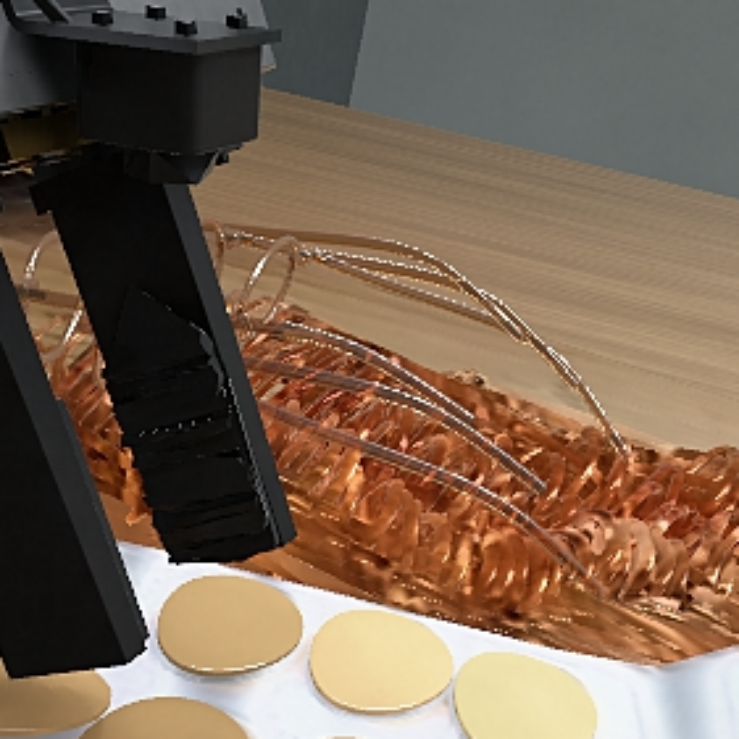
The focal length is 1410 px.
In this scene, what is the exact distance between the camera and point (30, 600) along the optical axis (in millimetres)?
243

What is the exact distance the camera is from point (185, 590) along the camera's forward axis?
0.37 metres

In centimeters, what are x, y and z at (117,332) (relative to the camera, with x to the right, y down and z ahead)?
(-5.2, -0.7, 29.0)

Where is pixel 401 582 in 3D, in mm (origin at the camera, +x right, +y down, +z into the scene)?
(9, 63, 411)

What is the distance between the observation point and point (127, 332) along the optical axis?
0.29 m

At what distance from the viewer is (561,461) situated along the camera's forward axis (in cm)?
52.0

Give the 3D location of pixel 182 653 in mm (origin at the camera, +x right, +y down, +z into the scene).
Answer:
(-46, 70, 340)

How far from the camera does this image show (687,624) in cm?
44.2

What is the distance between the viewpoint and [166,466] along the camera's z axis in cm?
29.2

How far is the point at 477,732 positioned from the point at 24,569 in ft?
0.45

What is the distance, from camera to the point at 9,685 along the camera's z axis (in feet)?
0.97

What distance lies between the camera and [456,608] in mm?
408

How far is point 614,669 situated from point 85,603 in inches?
7.44

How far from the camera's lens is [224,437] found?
0.28 meters
